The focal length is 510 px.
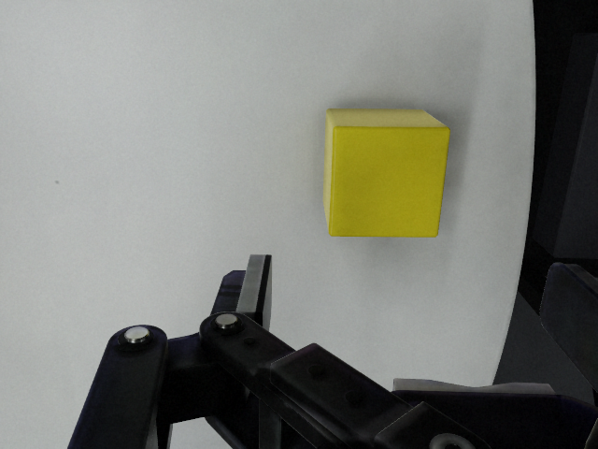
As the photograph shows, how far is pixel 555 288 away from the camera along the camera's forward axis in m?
0.152

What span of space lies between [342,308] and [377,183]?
103 mm

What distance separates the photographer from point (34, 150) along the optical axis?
0.263 meters

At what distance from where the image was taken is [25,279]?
29.0 cm

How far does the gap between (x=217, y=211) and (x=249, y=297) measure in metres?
0.154

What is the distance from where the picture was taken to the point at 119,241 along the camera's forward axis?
0.924ft

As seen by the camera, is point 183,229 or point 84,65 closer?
point 84,65

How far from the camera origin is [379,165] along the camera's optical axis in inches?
8.46

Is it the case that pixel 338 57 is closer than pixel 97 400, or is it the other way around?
pixel 97 400

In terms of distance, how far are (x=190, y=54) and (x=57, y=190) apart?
0.337ft

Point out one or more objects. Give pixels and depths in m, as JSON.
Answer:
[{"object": "yellow block", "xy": [368, 186], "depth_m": 0.218}]

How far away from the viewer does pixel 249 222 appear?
0.277 metres

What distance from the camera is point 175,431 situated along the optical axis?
1.081 ft

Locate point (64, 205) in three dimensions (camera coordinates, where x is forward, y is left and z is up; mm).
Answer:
(274, 127, 10)

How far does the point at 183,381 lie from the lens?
108mm

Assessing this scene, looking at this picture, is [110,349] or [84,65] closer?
[110,349]

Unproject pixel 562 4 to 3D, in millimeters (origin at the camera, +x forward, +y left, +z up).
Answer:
(805, -418, 350)

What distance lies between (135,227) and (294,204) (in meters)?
0.089
